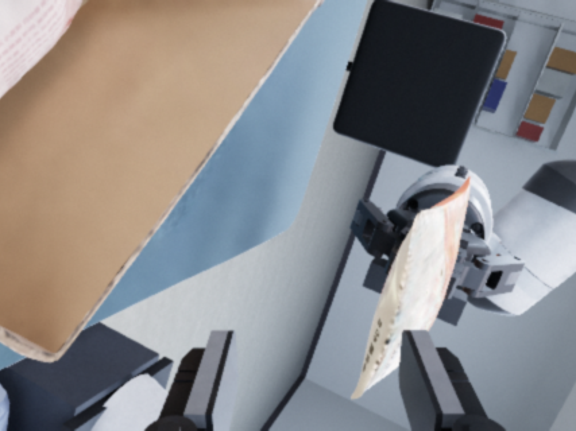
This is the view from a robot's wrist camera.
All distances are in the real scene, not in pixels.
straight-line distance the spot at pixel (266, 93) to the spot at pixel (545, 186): 34 cm
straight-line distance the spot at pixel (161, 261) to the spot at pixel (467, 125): 119 cm
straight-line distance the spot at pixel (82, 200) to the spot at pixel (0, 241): 4 cm
